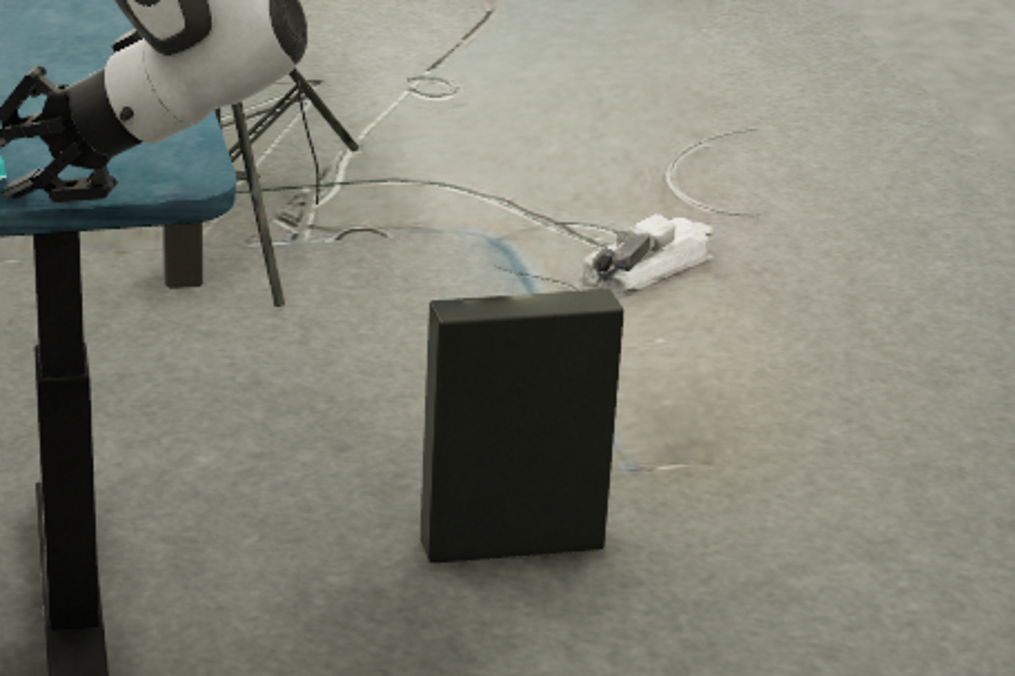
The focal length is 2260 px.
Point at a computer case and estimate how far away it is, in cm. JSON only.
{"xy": [497, 488], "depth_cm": 282.9}
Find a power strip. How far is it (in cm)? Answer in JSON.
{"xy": [680, 252], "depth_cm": 355.6}
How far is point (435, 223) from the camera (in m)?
3.709
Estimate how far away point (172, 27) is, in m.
1.910
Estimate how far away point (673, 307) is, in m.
3.457
